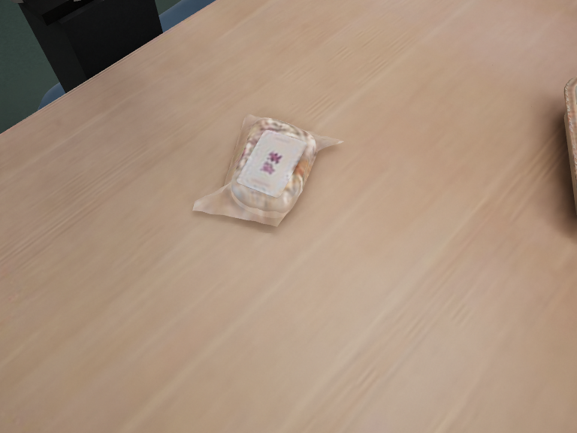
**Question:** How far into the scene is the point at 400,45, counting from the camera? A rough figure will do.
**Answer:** 0.61 metres

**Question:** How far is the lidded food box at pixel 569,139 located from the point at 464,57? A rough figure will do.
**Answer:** 0.16 metres

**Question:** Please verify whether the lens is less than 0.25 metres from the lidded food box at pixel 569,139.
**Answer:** no

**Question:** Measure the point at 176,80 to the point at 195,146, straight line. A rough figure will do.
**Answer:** 0.10 metres

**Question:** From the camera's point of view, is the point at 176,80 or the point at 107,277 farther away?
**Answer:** the point at 176,80

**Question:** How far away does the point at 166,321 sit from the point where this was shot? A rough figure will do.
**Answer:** 0.43 metres

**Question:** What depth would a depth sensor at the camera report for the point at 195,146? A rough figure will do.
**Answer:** 0.53 metres

